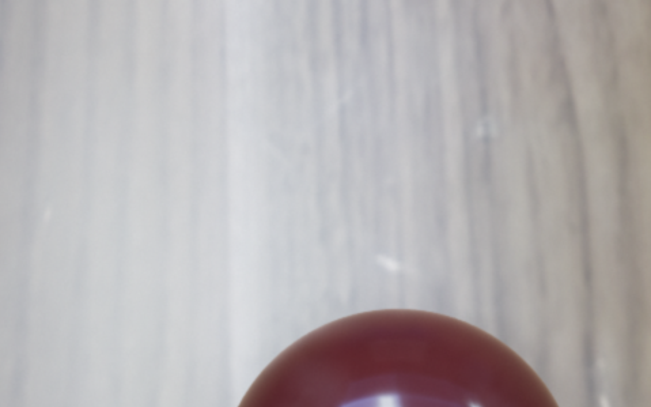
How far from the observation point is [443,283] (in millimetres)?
376

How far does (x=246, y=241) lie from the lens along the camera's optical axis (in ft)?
1.25

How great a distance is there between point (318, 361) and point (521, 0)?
10.3 cm

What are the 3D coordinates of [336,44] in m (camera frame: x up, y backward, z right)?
(0.029, -0.395, 0.002)

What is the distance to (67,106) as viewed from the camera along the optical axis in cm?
39.3

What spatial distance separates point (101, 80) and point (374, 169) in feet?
0.17

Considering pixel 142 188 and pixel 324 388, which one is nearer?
pixel 324 388

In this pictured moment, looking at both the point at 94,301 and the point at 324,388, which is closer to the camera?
the point at 324,388

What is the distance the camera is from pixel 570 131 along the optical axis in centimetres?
38.6

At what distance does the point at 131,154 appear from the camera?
389 mm

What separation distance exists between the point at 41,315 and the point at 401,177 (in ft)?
0.22

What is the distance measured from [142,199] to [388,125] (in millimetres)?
45

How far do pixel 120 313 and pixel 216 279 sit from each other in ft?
0.06

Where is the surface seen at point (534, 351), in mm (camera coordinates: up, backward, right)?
(-25, -370, 35)

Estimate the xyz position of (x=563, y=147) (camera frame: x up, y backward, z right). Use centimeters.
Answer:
(1.0, -38.5, 4.2)

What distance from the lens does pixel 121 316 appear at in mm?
376

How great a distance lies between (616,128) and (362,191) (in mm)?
46

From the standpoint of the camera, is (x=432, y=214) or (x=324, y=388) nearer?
(x=324, y=388)

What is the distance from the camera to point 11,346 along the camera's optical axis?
0.38m

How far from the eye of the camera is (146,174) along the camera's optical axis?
0.39m

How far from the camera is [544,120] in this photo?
387 mm
